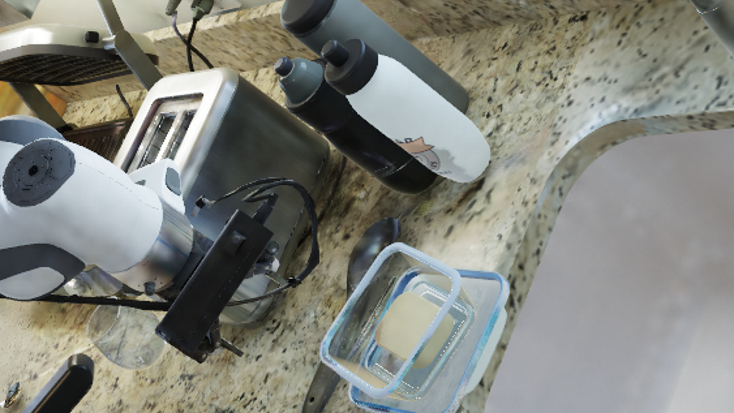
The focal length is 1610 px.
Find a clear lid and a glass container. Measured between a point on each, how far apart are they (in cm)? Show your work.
Clear lid: at (466, 362), depth ≈ 164.5 cm
Glass container: at (365, 366), depth ≈ 174.4 cm
Offset in the image plane ≈ 9.5 cm
Depth offset = 174.4 - 164.5 = 9.9 cm
Straight-line distance = √(offset in the image plane² + depth offset²) = √(9.5² + 9.9²) = 13.7 cm
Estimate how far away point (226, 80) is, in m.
1.91
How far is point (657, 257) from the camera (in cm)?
177.9
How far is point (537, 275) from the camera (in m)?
1.70
